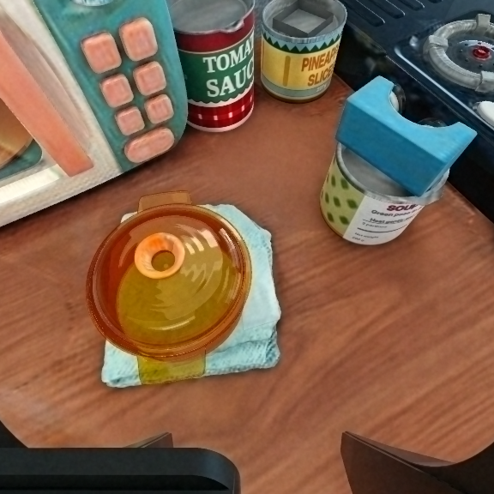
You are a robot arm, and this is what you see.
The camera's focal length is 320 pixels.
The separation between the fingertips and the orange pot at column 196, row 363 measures 43 millimeters.
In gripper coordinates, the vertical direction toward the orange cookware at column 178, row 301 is up.
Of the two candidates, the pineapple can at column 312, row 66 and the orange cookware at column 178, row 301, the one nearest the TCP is the orange cookware.
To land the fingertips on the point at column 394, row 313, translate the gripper 90 millimeters right, 17 millimeters up and 79 millimeters forward.
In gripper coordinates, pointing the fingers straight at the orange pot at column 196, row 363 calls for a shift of 29 millimeters left and 24 millimeters up.
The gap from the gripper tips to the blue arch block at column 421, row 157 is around 156 millimeters.
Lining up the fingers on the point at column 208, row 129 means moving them 41 millimeters left and 131 millimeters up.
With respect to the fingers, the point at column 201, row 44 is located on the left.
